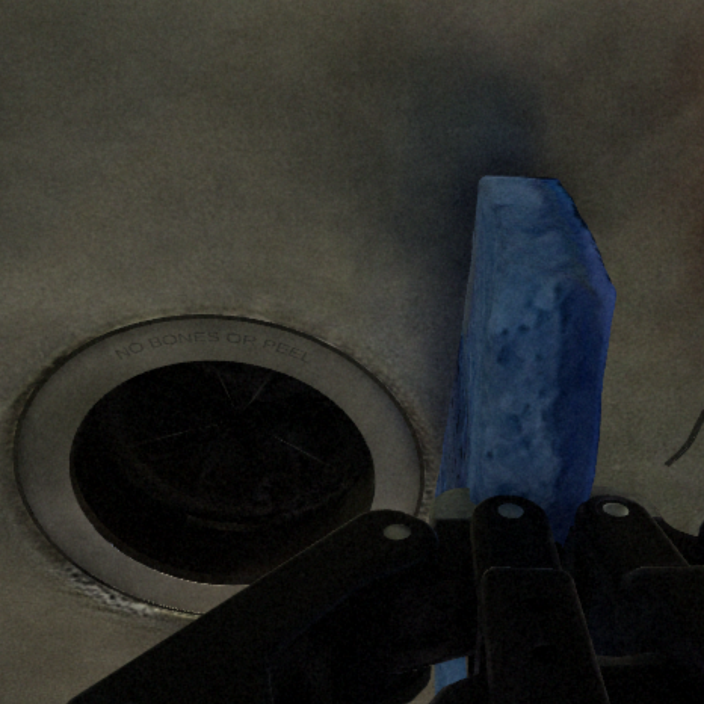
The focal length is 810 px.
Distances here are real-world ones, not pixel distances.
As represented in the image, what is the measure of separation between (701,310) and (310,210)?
0.104 meters

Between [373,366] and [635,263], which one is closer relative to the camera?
[635,263]

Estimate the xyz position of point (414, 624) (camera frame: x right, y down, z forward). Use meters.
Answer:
(0.009, 0.040, 0.118)

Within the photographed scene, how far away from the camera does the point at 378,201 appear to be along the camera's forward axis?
0.192 metres

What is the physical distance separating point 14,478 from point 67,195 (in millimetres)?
93

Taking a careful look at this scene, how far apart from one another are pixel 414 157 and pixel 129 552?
0.514 feet

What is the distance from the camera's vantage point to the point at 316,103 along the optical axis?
0.179m

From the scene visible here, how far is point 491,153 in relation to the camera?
18.4cm

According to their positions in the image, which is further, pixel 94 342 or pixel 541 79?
pixel 94 342

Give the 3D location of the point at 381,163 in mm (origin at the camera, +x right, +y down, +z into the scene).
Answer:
(7, -43, 186)

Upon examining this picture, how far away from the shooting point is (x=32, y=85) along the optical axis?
178 millimetres

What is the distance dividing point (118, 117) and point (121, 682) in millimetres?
128

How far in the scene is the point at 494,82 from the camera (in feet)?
0.573

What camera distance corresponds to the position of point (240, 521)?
0.289 m

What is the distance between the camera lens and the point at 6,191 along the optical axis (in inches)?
7.54

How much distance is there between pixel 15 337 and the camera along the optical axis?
0.704ft

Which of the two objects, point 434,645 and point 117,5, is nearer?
point 434,645

